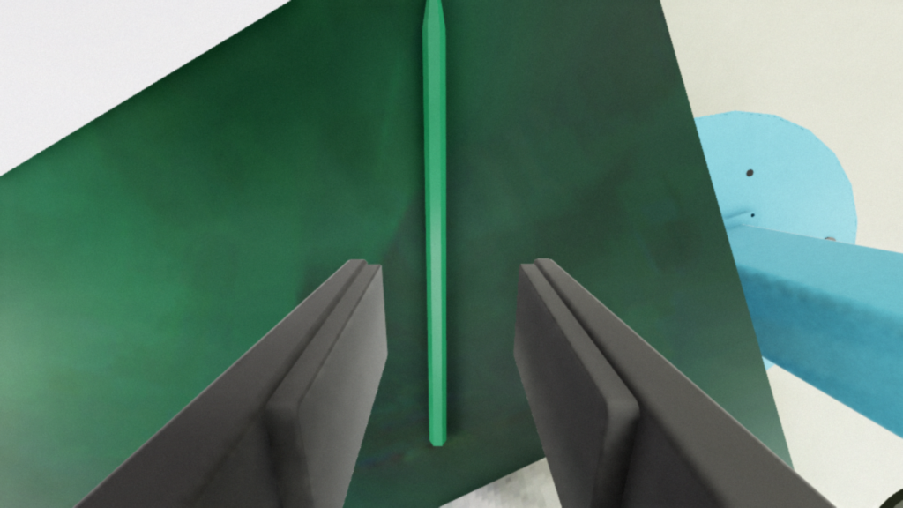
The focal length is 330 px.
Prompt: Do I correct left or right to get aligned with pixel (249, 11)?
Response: left

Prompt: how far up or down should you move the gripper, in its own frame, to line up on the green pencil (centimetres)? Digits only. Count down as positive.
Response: -5

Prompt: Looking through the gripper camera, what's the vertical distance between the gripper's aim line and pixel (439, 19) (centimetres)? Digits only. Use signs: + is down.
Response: -7

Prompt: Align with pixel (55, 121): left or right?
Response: left

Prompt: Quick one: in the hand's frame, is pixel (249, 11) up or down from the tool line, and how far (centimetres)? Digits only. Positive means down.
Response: -7

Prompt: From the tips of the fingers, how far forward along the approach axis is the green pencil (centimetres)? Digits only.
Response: 5

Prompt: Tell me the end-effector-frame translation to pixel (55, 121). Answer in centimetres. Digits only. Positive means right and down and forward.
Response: (-12, -4, 4)

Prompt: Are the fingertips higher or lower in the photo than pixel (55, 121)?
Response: lower

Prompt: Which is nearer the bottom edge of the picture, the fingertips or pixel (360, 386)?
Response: pixel (360, 386)

